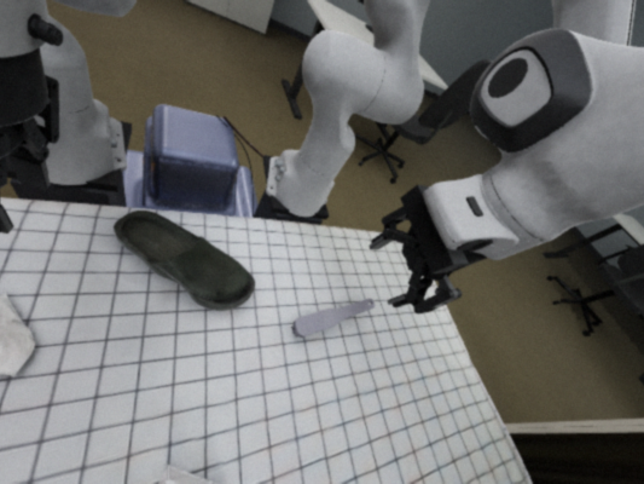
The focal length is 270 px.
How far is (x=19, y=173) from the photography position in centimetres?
23.3

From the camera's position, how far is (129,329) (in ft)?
1.340

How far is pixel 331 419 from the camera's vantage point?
1.587 ft

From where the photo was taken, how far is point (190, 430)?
38.0 cm

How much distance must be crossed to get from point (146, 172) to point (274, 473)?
0.726m

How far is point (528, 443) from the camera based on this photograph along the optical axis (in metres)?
0.908

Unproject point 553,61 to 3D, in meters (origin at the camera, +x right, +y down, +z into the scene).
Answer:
(0.180, -0.142, 0.218)

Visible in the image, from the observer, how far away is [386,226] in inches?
16.38

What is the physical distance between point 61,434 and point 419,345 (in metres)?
0.677

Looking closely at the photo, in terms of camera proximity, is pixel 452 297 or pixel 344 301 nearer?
pixel 452 297

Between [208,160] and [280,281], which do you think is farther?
[208,160]

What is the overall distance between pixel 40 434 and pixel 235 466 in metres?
0.248

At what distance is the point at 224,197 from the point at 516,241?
70.8cm

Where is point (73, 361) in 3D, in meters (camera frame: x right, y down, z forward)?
(-0.354, 0.168, 0.357)

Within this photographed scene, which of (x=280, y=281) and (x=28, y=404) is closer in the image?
(x=28, y=404)

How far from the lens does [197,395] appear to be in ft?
1.334

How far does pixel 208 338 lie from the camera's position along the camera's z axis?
457 millimetres

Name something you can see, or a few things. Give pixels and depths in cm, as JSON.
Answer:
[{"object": "grey brush", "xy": [309, 322], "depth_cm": 52.3}, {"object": "slipper", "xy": [235, 286], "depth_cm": 48.4}]
